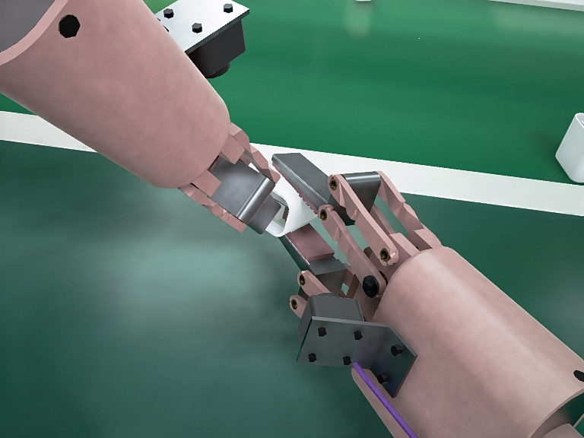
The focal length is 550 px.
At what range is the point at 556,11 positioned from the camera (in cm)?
76.5

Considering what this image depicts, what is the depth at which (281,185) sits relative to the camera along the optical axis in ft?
1.026

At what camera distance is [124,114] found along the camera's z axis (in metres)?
0.148

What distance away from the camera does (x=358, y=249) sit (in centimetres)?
26.4

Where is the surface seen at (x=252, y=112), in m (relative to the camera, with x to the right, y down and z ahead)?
(-0.039, -0.104, 0.537)

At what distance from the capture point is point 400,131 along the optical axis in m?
0.531

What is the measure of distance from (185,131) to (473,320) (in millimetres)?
127

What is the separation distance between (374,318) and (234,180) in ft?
0.291

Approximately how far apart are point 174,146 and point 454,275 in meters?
0.125

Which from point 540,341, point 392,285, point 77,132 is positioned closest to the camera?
point 77,132

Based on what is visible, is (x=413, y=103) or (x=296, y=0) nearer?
(x=413, y=103)

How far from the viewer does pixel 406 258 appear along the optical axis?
240 mm

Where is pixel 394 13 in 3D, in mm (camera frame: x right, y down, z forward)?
(134, -270, 722)

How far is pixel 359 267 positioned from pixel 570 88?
0.480m

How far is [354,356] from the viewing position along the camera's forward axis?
243mm

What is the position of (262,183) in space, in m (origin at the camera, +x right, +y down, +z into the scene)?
(-0.013, -0.016, 0.244)

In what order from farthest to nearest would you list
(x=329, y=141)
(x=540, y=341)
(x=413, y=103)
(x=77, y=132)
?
(x=413, y=103) > (x=329, y=141) > (x=540, y=341) > (x=77, y=132)

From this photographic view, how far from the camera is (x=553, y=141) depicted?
21.20 inches

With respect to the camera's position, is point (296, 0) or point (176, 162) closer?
point (176, 162)

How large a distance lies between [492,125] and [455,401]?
1.312 feet

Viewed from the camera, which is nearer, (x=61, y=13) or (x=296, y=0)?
(x=61, y=13)

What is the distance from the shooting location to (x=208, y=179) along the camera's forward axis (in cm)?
20.0

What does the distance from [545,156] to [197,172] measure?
0.432 meters
